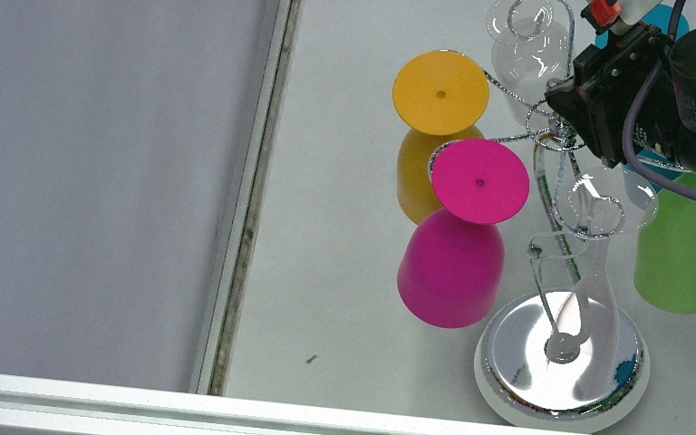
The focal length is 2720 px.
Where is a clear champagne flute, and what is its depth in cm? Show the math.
Location: (587, 372)
Endpoints: (557, 312), (618, 324)
Size in the image = sqrt((618 - 557)^2 + (324 - 312)^2) = 62 px
True size ≈ 4.9 cm
Distance from the camera = focal length * true size / size in the image = 2720 * 4.9 / 62 = 215.0 cm
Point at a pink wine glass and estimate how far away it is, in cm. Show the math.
Location: (460, 268)
Endpoints: (423, 219), (504, 247)
Size in the image = sqrt((504 - 423)^2 + (247 - 219)^2) = 86 px
True size ≈ 6.8 cm
Distance from the camera = focal length * true size / size in the image = 2720 * 6.8 / 86 = 215.1 cm
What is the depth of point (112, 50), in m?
1.977
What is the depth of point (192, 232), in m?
2.392
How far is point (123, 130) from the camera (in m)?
2.048
